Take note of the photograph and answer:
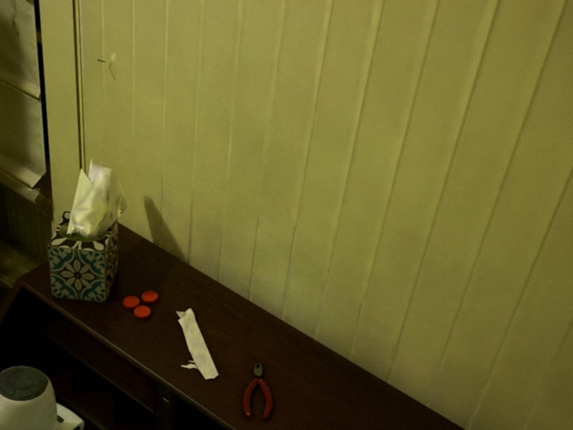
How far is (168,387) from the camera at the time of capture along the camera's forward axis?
1340 mm

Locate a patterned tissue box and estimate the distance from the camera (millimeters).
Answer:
[89, 271], 1435 millimeters

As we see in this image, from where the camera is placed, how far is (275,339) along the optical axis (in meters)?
1.458

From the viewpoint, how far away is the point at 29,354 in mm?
1619

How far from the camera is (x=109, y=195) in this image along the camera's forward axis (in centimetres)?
147.6

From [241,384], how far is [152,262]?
0.375m

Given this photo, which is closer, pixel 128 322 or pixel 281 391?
pixel 281 391

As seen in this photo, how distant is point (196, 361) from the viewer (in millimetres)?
1381

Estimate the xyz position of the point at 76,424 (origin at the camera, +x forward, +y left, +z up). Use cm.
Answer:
(119.4, 33.2, -33.1)

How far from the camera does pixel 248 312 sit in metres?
1.509

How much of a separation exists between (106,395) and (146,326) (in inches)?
10.55

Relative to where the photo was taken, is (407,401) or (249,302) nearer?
(407,401)

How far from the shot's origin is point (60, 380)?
163.1cm

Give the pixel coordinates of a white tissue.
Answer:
(195,346)

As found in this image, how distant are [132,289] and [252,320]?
0.253m

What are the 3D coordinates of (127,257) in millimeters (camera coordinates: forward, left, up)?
(1600, 337, -90)

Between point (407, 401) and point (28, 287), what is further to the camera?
point (28, 287)

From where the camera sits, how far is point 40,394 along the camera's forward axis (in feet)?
3.466

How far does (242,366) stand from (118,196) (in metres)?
0.422

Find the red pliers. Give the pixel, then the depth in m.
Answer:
(246,402), 1.312 m
